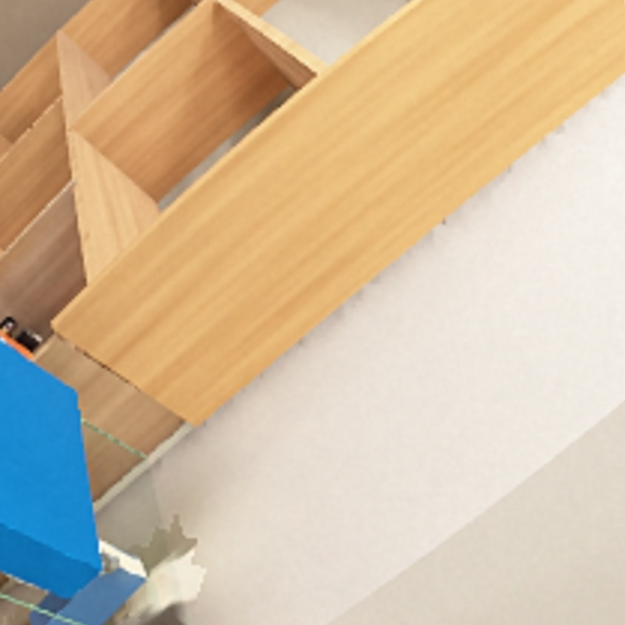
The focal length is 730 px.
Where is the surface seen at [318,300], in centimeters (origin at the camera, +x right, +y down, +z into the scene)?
(0.8, -1.5, 93.6)

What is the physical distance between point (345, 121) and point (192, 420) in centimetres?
44.9

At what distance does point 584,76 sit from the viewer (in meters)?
0.87

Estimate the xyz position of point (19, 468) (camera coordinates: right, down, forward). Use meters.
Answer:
(-0.272, 0.139, 0.622)

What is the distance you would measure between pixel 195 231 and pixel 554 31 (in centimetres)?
50.1

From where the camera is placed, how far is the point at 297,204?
849 mm

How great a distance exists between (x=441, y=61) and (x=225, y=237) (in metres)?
0.33

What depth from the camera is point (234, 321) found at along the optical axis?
910 mm

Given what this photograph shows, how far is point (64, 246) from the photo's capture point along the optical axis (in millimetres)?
1112

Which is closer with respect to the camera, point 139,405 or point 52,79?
point 139,405

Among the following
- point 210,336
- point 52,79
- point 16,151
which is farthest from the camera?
point 52,79

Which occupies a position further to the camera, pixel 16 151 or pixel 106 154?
pixel 16 151

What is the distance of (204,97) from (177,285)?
587 millimetres

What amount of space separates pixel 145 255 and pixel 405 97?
35.0 cm

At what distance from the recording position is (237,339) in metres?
0.93

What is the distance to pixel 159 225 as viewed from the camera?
804 mm

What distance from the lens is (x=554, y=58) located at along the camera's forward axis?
844 millimetres

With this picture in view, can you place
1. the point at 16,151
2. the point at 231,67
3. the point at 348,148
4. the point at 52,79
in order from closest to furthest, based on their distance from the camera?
the point at 348,148, the point at 231,67, the point at 16,151, the point at 52,79

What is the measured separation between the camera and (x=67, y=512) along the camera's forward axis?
0.64 meters

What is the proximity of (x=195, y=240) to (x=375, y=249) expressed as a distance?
23.2 cm

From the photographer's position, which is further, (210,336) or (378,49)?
(210,336)

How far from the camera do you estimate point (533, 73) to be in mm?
847

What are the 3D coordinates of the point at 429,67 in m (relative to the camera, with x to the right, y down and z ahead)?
(0.133, -0.285, 0.802)
